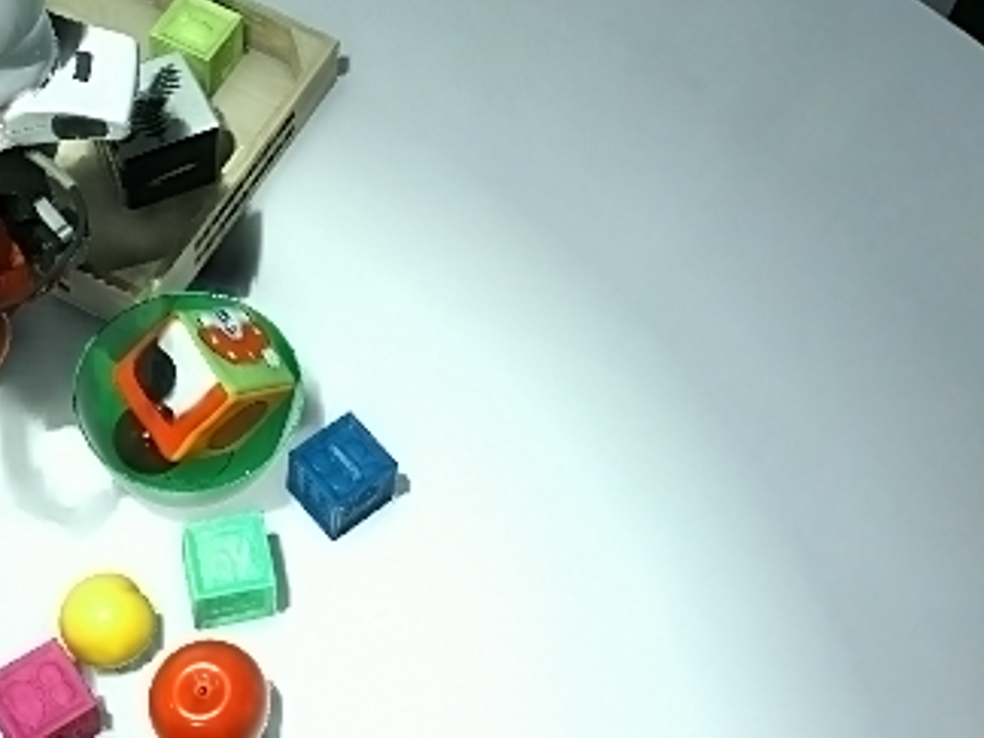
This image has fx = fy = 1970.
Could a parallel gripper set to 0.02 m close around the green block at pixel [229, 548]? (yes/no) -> no
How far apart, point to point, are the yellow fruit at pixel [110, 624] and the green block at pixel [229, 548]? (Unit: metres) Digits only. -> 0.09
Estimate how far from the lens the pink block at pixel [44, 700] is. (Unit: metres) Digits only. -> 1.22
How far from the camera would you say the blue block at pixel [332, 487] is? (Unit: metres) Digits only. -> 1.33
